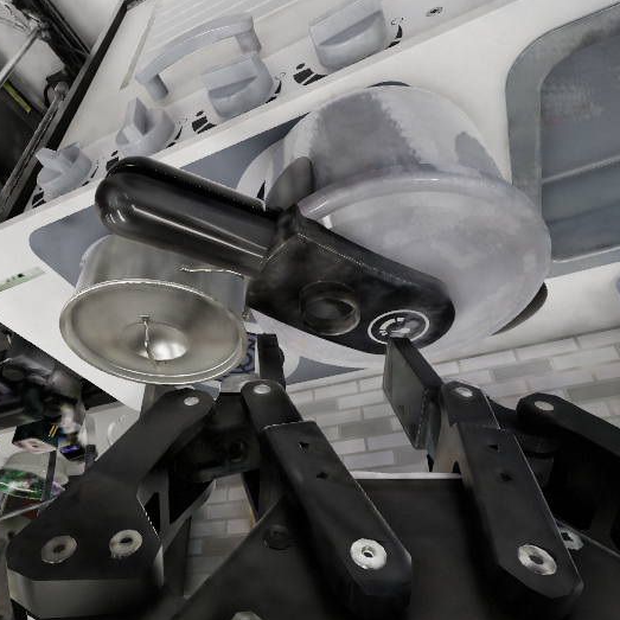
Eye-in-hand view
Of the silver metal pot lid at 210,345 and the grey lid at 372,232, which one is farther from the camera? Answer: silver metal pot lid
the depth at the spot at pixel 349,217, in centimeters? Leave out the unit. Answer: 17
Report the depth value at the spot at pixel 235,428. [centimeters] Leave out the unit. Answer: 12
